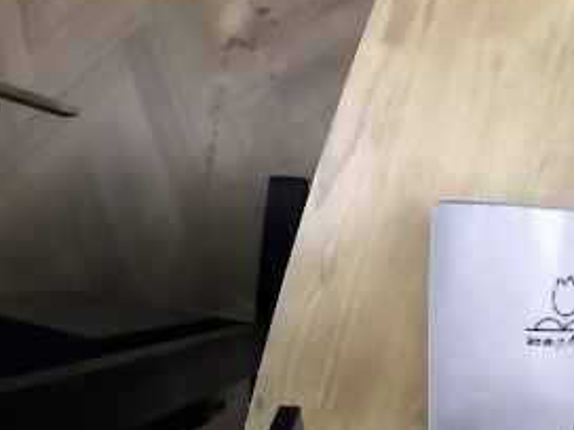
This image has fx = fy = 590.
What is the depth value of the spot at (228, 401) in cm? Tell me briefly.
Around 109.5 cm.

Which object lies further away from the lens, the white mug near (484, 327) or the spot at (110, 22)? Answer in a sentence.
The spot at (110, 22) is more distant.

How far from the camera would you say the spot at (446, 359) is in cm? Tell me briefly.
22.8 cm, roughly.

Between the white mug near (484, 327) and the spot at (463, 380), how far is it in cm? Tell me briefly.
About 2.4 cm.

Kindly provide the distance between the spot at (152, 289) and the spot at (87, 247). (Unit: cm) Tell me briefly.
About 20.3 cm.

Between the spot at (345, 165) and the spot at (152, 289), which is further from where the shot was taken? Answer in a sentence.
The spot at (152, 289) is the more distant one.

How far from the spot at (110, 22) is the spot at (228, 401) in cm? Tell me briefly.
Just about 87.5 cm.

